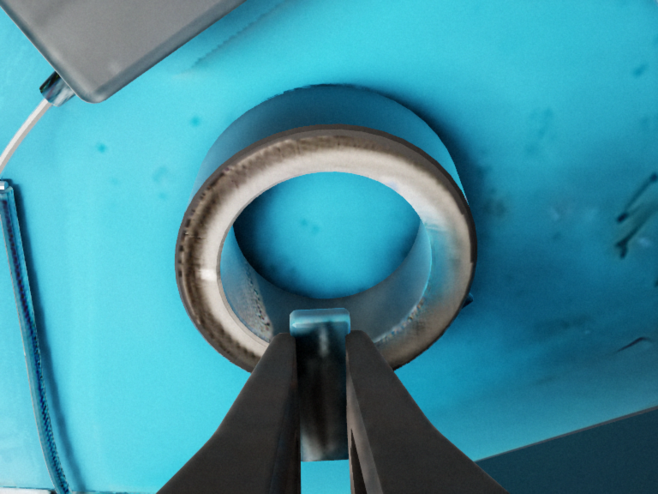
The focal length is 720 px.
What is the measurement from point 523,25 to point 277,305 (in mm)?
68

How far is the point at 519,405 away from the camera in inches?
6.83

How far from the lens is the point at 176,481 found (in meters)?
0.070

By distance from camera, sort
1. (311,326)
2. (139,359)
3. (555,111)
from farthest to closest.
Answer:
(139,359) → (555,111) → (311,326)

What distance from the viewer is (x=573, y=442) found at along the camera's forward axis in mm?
1216

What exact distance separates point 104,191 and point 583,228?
0.304 feet

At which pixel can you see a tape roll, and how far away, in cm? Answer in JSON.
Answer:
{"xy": [228, 177], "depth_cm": 11.2}

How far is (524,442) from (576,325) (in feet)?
0.182

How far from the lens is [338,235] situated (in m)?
0.141

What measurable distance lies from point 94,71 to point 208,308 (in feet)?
0.158

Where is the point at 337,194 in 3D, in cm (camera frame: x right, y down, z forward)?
(0.2, -1.0, 13.6)

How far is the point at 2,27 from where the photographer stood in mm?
120

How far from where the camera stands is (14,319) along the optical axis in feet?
0.493

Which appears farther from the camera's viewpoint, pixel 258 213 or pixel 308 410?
pixel 258 213

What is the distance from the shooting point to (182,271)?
12.0 centimetres

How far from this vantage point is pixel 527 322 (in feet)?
0.498

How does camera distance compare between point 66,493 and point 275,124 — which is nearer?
point 275,124

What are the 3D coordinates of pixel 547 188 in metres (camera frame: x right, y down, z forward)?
(0.042, -0.011, 0.136)
